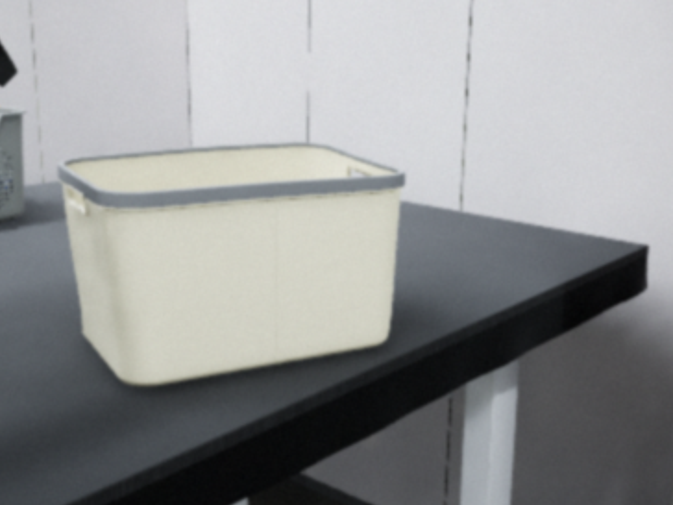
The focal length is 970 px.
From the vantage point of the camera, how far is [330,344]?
3.505 feet

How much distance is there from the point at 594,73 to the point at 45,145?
3.749 ft

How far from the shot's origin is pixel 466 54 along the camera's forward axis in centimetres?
179.9

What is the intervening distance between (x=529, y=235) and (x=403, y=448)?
2.146 ft

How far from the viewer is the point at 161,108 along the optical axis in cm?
230.4

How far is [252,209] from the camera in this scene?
0.98 m

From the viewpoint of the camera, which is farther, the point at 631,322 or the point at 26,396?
the point at 631,322

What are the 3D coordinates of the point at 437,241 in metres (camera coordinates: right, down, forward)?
(0.167, -0.018, 1.604)

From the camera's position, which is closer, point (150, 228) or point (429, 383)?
point (150, 228)

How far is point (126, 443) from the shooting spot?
86.5 centimetres

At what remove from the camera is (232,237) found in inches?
38.41

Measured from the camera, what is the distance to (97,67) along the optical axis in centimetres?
214.7

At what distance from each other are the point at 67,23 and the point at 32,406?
1324mm

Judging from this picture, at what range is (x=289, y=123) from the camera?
7.043 ft

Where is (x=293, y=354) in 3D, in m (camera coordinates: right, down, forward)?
(-0.047, 0.111, 1.049)

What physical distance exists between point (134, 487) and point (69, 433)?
110 millimetres

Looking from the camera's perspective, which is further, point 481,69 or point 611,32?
point 481,69
